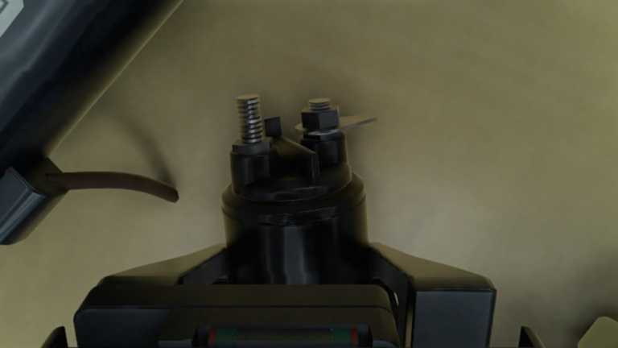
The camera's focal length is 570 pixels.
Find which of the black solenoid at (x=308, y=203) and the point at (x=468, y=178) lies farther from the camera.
the point at (x=468, y=178)
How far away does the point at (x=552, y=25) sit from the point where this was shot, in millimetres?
200 mm
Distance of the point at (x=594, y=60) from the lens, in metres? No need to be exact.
0.20 m
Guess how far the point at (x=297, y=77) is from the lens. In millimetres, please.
209 mm
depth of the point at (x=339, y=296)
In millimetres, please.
124 mm
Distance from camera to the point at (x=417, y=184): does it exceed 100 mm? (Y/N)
Y
